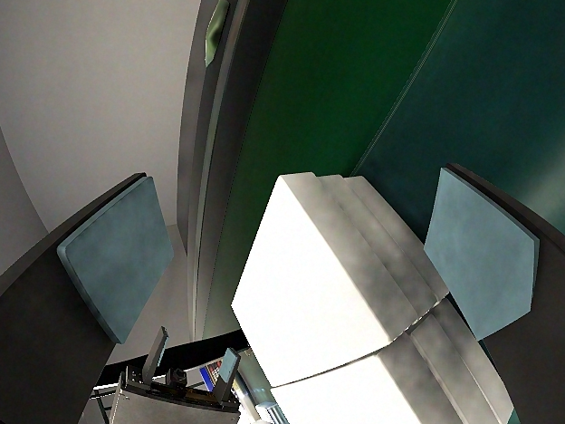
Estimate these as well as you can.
From the viewpoint of this photo, point (373, 124) is 17.2 cm away.
From the viewpoint of this photo, point (448, 316) is 12.7 cm away.
From the viewpoint of this photo, point (269, 399) is 49.7 cm away.
From the viewpoint of this photo, point (288, 146) is 26.7 cm away.
From the viewpoint of this photo, point (297, 23) is 21.2 cm away.
